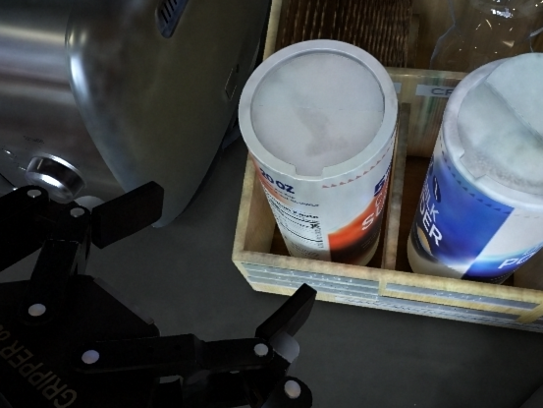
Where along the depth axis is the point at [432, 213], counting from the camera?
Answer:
The depth is 26.7 centimetres.
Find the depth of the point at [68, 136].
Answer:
Estimated at 30.2 centimetres.
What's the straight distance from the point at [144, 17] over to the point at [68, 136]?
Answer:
Close to 8.4 centimetres.
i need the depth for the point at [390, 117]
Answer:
22.5 centimetres.
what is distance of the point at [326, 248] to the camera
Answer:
Roughly 31.0 centimetres.
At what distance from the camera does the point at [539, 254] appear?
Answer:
It's 30.9 centimetres away.
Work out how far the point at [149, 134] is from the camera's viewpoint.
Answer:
31.7 centimetres.
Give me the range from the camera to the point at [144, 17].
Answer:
27.9 centimetres or so.
